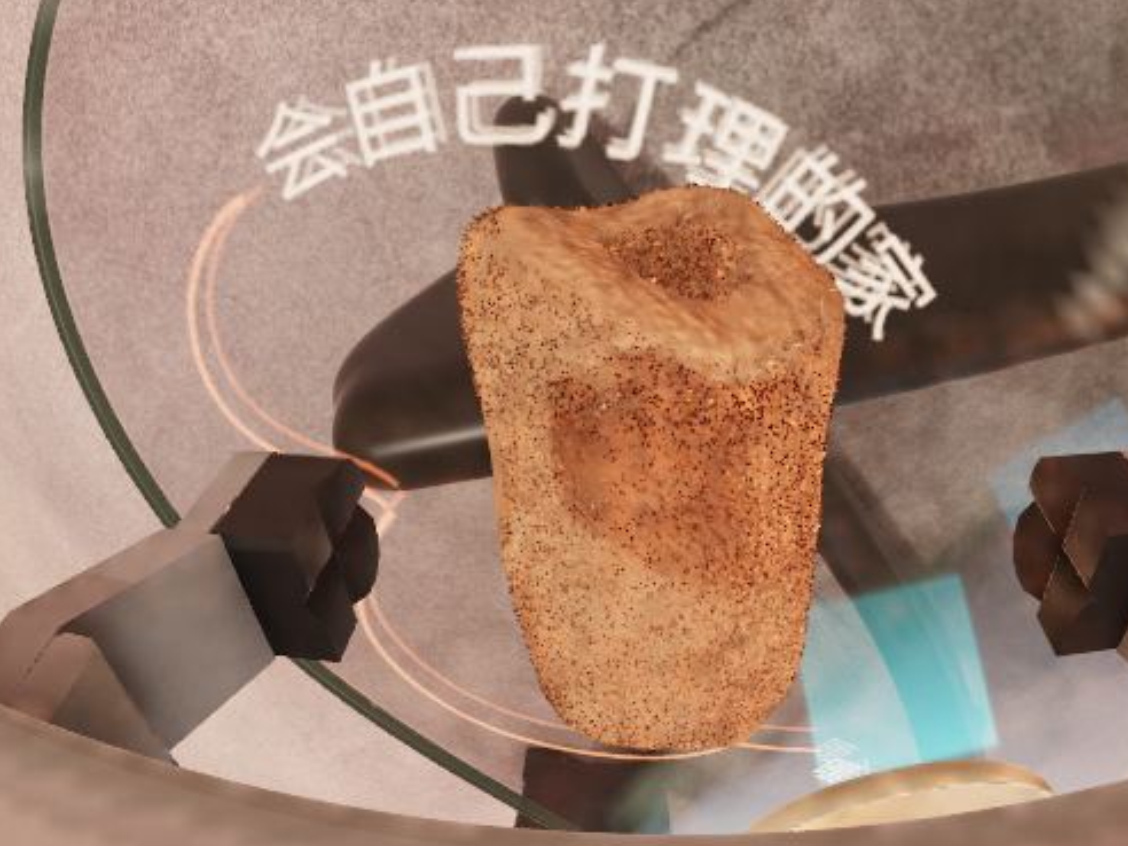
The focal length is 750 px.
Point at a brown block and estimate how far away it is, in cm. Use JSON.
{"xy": [656, 310], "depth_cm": 15.1}
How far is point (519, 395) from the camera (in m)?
0.172
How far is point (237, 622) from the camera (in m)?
0.064
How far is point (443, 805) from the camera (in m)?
1.019
